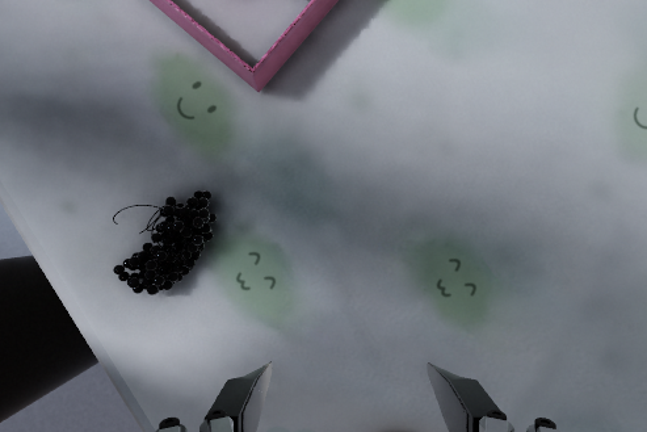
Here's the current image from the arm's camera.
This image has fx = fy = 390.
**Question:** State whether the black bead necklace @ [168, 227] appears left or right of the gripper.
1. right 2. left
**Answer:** 2.

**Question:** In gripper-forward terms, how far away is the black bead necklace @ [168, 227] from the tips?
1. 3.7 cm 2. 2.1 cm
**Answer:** 1.

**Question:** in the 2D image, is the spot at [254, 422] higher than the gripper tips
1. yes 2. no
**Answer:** 2.

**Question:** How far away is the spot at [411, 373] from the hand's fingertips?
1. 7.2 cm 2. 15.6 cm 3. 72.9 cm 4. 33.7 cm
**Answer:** 1.

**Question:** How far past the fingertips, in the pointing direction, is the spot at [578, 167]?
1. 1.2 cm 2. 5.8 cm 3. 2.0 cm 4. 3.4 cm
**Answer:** 2.

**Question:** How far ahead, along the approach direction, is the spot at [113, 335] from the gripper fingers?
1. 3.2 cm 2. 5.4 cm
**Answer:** 2.

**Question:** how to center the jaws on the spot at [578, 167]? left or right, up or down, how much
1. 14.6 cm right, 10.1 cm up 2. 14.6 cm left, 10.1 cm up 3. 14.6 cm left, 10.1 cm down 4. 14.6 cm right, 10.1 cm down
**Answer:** 1.

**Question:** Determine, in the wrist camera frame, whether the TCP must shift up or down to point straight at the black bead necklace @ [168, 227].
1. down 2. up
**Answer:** 2.

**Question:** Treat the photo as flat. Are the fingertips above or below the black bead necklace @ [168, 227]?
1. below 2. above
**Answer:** 1.

